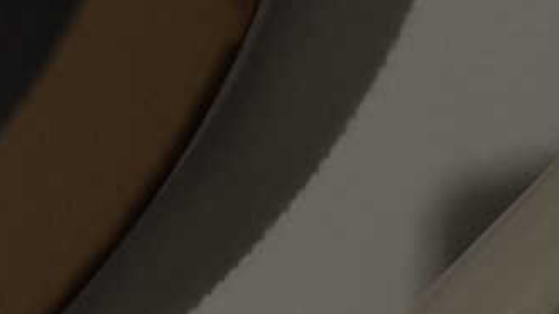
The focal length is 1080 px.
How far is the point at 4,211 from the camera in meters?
0.157

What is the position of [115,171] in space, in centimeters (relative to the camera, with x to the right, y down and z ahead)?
(-2.4, 0.2, 15.6)

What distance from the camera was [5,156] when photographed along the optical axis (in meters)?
0.156

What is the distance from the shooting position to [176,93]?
154 mm

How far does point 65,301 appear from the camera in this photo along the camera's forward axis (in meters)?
0.158

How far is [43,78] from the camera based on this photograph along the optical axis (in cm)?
15.5

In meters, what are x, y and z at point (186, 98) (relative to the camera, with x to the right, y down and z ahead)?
(-0.013, -0.008, 0.154)

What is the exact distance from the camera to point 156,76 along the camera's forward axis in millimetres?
154

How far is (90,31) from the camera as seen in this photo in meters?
0.154

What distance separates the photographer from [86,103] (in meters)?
0.155

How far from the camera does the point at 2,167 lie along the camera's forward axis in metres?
0.156
